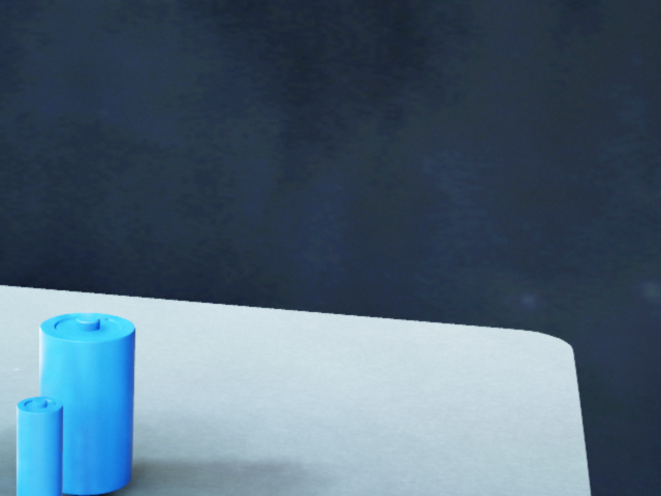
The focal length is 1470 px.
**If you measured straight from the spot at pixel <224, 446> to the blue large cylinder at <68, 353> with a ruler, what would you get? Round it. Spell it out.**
four inches

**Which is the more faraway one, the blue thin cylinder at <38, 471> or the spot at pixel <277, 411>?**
the spot at pixel <277, 411>

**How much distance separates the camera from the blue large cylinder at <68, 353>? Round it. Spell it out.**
twenty inches

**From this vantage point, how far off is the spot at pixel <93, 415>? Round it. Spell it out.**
twenty inches

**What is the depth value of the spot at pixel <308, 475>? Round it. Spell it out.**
twenty-two inches

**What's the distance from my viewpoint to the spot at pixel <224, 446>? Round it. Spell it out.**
twenty-three inches

